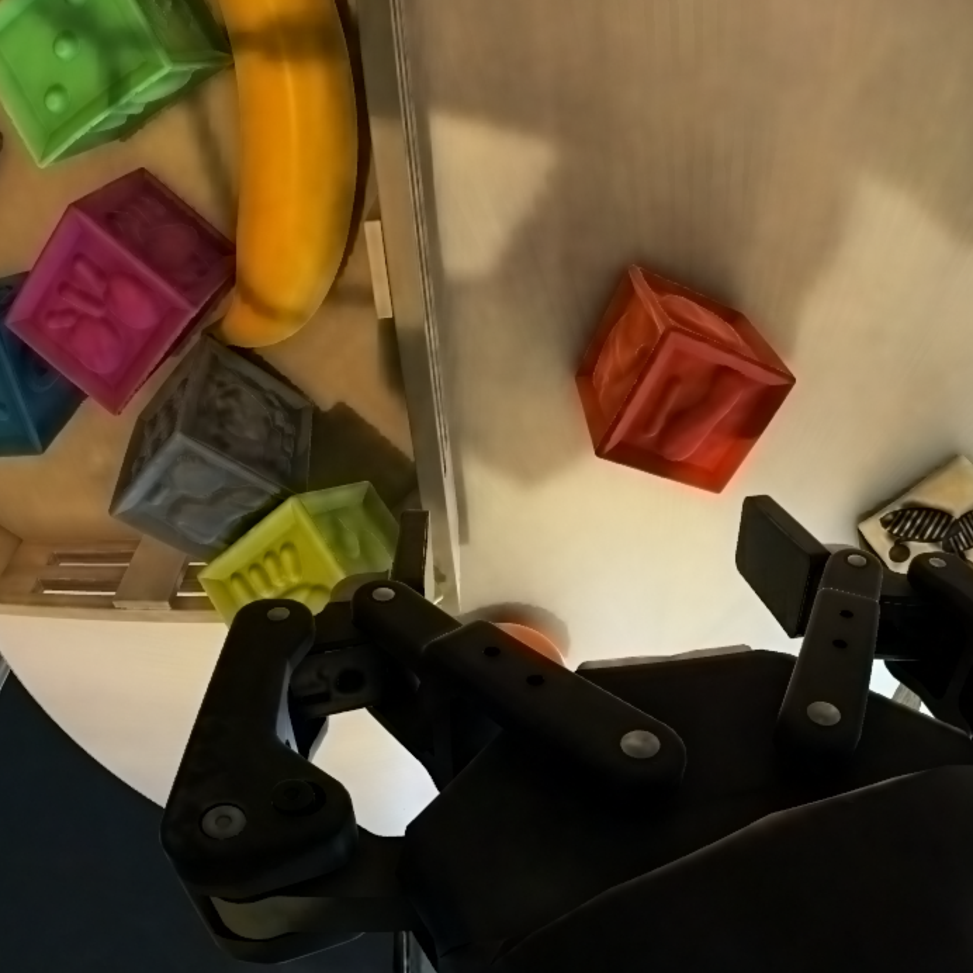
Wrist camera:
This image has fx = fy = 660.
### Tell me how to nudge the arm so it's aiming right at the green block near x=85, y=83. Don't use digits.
fourteen centimetres left / thirteen centimetres up

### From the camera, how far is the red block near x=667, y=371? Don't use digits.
twenty-one centimetres

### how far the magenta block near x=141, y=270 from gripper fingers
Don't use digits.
fifteen centimetres

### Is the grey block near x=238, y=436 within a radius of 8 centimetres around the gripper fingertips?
no

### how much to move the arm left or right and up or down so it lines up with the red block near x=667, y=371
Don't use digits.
three centimetres right / three centimetres up

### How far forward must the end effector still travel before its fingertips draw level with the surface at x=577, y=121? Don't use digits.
seven centimetres

